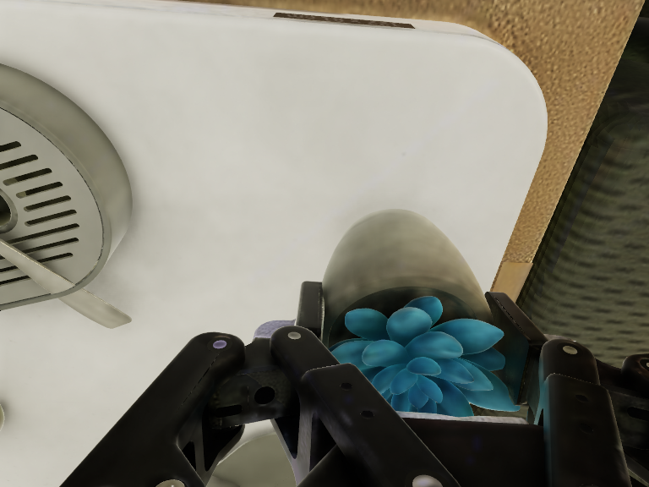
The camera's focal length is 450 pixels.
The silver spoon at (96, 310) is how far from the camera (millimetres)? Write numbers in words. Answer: Two hundred thirty millimetres.
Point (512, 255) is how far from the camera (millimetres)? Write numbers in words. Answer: Two hundred eighty-one millimetres.
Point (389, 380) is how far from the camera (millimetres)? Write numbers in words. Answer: One hundred thirty-two millimetres.
